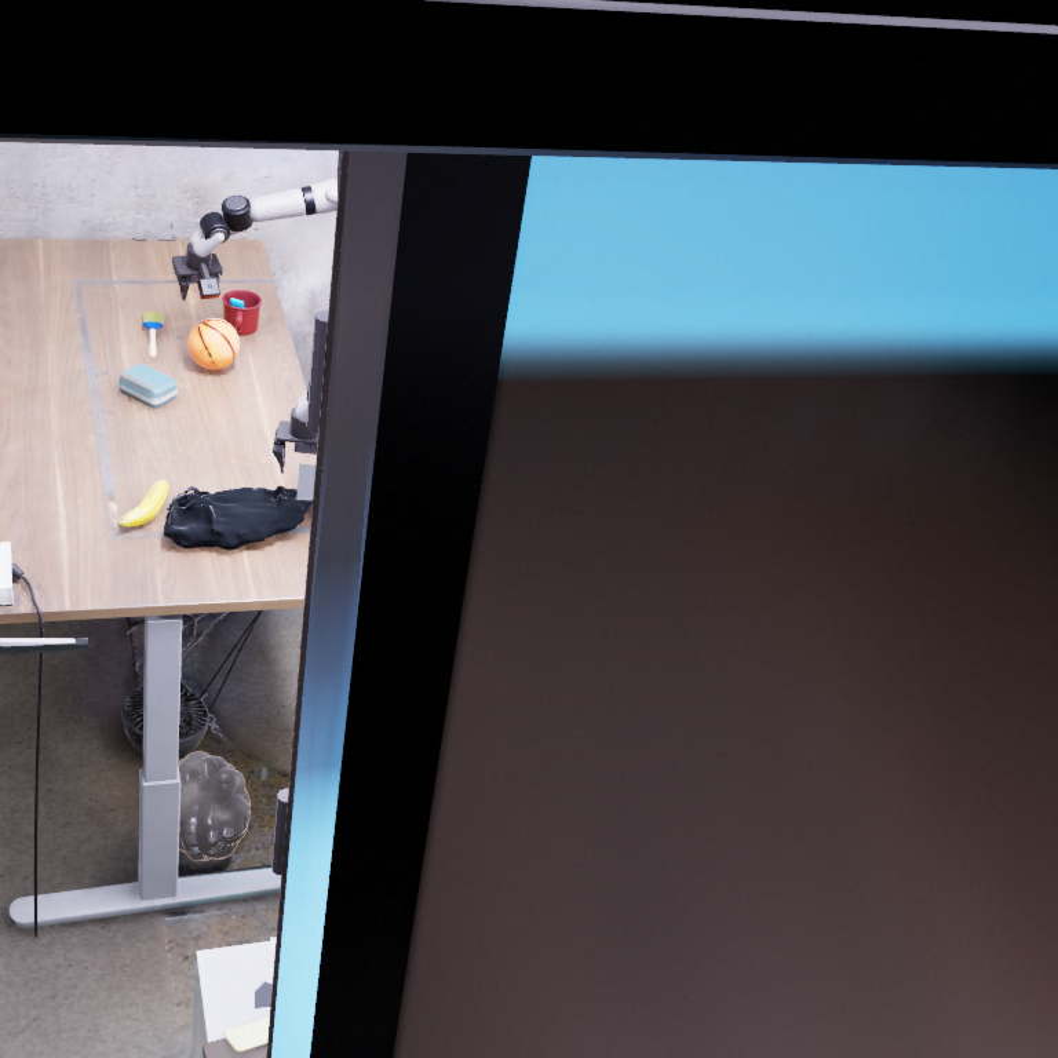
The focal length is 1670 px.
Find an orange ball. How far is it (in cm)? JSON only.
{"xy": [211, 340], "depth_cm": 377.0}
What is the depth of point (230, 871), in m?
3.75
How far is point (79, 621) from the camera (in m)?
4.40
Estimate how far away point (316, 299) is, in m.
4.54
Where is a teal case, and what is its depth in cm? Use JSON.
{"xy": [141, 390], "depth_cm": 367.1}
